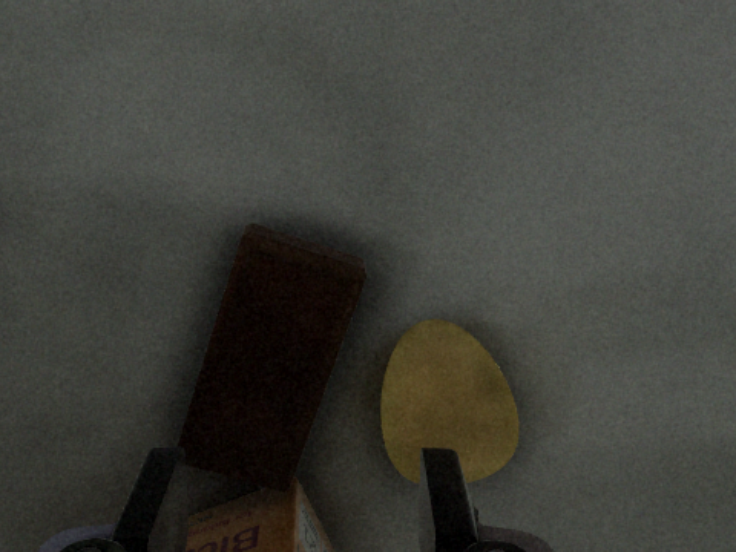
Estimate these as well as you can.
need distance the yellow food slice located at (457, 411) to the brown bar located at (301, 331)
About 4.7 cm.
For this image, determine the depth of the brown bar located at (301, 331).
About 21.2 cm.
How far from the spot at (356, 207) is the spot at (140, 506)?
About 9.7 cm.
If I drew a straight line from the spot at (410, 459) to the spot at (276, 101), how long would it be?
About 10.0 cm.
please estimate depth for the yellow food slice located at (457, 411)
About 22.2 cm.
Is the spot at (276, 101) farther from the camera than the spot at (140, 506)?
Yep.
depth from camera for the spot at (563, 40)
About 20.1 cm.
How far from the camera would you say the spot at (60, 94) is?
About 19.8 cm.
